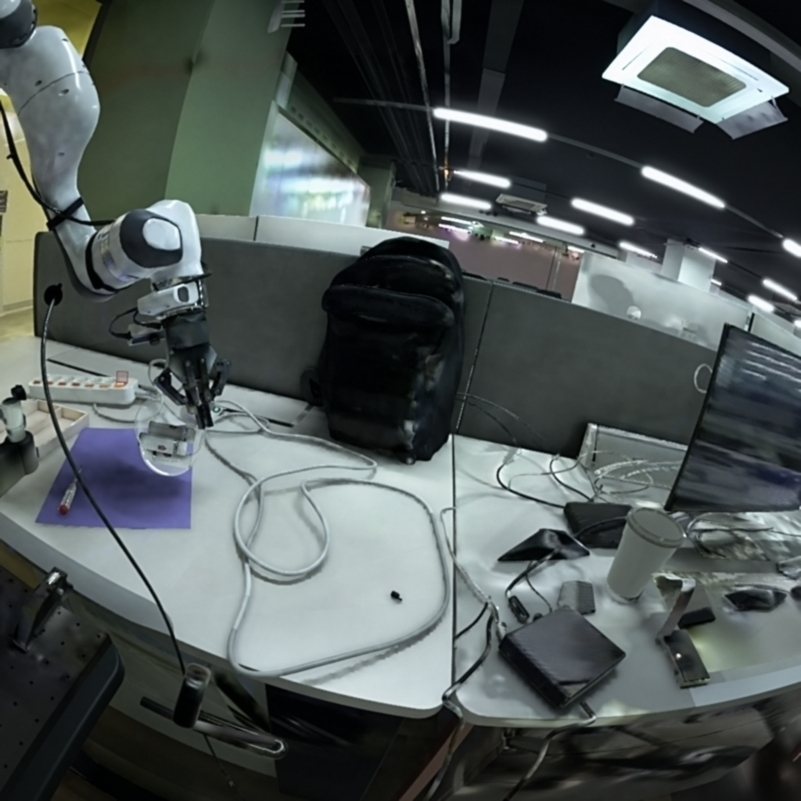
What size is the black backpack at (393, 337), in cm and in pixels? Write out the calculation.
Real size ≈ 45.8 cm
Opposite edges: (363, 448), (420, 239)
Apparent size = √((420 − 363)² + (448 − 239)²) = 217 px
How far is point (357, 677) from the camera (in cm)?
37.4
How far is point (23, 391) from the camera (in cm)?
24.0
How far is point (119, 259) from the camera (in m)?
0.419
